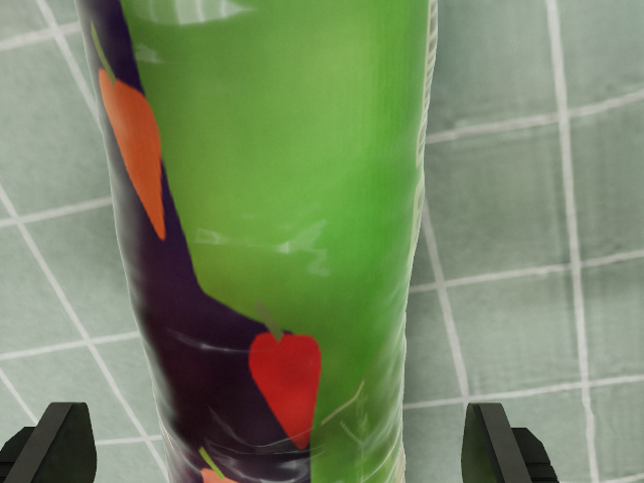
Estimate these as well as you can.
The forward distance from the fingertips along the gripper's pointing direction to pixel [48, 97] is 4.7cm.
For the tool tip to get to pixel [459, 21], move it 4.2cm to the right, 8.5cm up and 3.4cm forward.
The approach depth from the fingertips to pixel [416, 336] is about 4.8cm.
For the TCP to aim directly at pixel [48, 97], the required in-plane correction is 6.1cm to the left and 6.5cm up.
